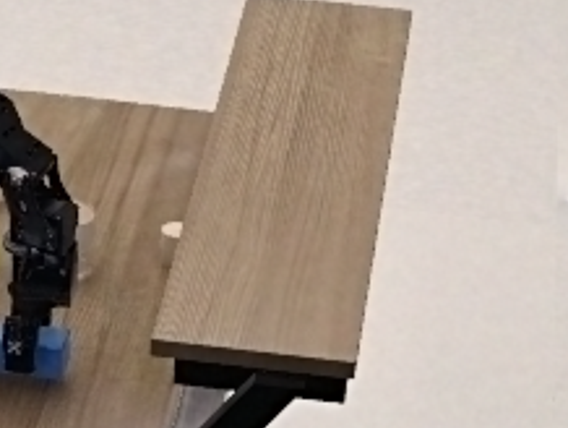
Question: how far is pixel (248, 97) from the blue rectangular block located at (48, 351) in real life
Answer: 33 centimetres

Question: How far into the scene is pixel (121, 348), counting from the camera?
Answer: 178 centimetres

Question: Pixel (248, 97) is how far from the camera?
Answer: 190 centimetres

